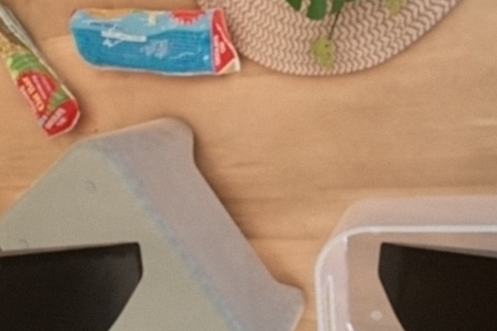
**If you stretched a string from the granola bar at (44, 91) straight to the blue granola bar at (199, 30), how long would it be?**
approx 13 cm

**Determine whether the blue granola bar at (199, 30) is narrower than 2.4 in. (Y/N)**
Y

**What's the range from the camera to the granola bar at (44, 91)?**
About 23 cm from the camera.

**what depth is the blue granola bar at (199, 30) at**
Depth: 19 cm.

